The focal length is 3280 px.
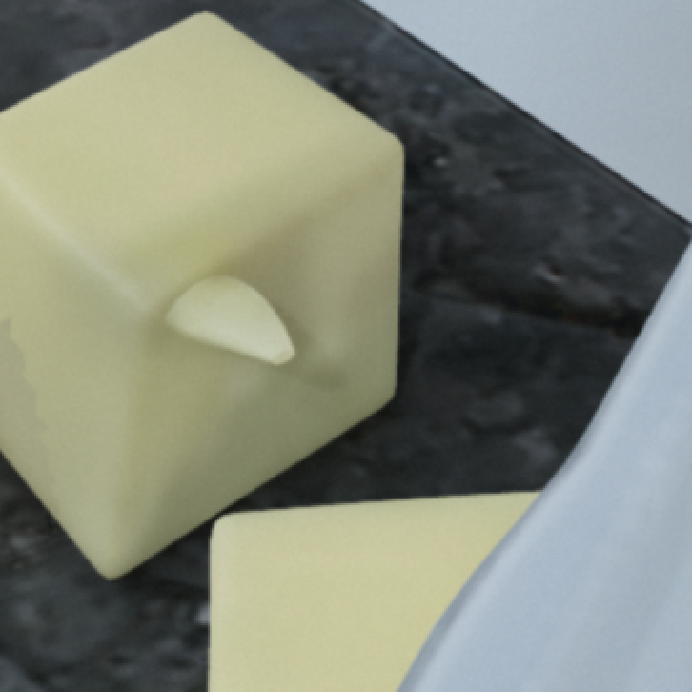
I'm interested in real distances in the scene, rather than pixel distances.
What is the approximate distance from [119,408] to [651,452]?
196 mm

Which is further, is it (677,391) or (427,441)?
(427,441)

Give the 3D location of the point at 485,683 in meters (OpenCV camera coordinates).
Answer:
(0.021, 0.050, 0.492)

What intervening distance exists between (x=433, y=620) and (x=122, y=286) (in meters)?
0.120

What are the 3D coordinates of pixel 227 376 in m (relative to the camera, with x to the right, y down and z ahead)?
(-0.026, 0.007, 0.719)

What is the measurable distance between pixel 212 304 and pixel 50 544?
9.4 cm

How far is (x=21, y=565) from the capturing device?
744 mm

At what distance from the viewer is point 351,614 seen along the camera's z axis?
0.607 meters

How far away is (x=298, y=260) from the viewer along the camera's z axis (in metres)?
0.713

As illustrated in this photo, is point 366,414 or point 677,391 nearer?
point 677,391

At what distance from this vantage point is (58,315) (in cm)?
71.0

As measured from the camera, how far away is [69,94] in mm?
732

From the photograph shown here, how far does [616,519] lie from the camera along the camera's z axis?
520 mm

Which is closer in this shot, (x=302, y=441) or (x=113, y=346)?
(x=113, y=346)

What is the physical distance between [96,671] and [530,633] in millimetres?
234

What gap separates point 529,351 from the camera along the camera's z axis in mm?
796

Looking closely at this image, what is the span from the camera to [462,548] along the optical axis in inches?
24.37
